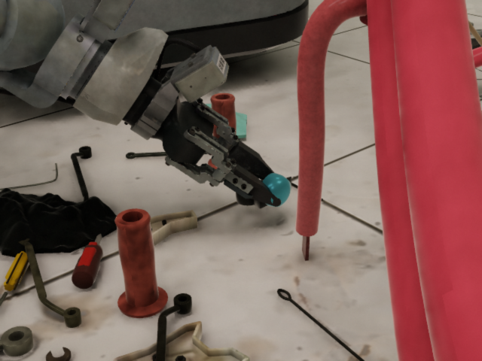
gripper aperture needed for the red handled screwdriver located at x=90, y=267?
1.9 cm.
Kindly provide the distance between the thin black wire located at x=289, y=298 and the yellow screwdriver handle located at x=21, y=265.
1: 24.7 cm 2: 51.9 cm
1: 24.7 cm
Which sits further from the lens, the bent socket wrench located at x=71, y=317 or the teal rounded cap located at x=279, y=180?
1: the bent socket wrench 2: the teal rounded cap
2: the teal rounded cap
